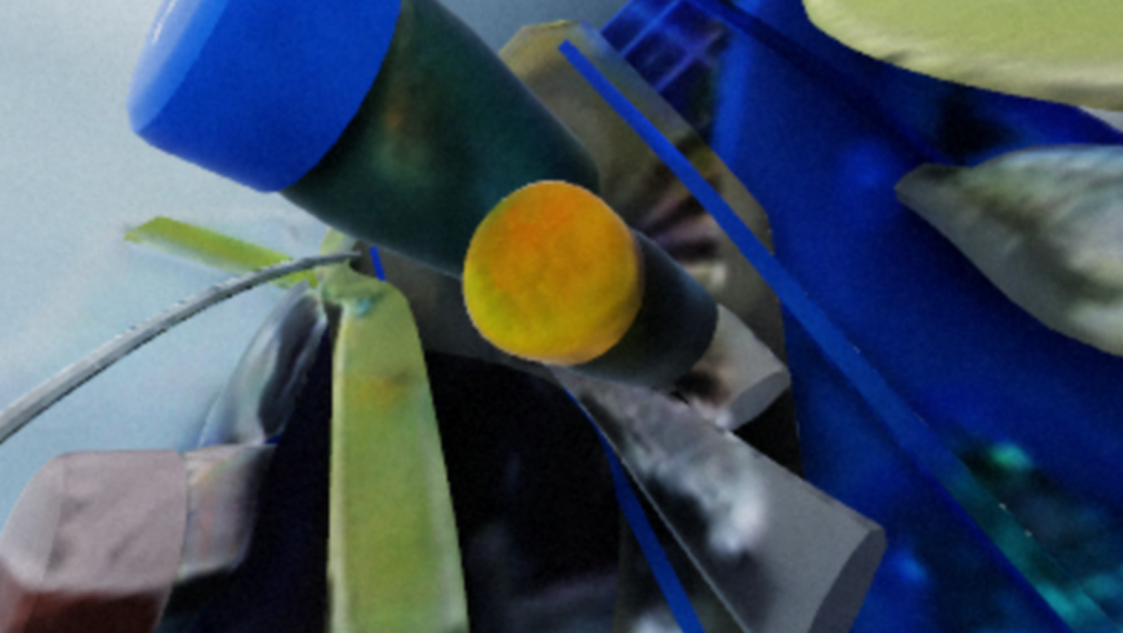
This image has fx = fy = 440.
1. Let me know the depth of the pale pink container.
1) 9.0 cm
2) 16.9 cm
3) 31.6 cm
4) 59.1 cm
2) 16.9 cm
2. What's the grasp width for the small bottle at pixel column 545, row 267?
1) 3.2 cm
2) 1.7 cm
1) 3.2 cm
